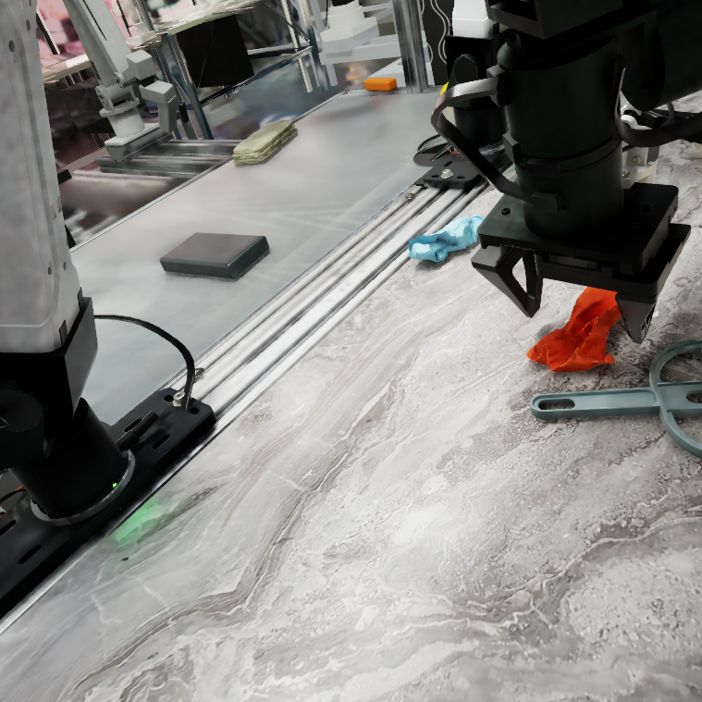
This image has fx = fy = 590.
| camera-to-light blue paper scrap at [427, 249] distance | 561 mm |
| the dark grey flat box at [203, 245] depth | 692 mm |
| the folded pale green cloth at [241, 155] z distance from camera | 957 mm |
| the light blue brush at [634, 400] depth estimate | 371 mm |
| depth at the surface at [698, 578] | 281 mm |
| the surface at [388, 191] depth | 734 mm |
